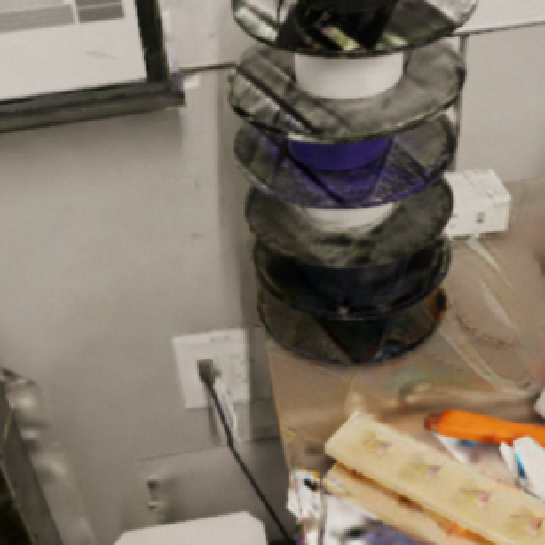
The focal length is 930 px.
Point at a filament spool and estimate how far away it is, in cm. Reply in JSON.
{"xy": [348, 245], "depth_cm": 85.8}
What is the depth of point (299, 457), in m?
0.863
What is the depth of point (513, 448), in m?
0.844
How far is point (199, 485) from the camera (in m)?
1.521
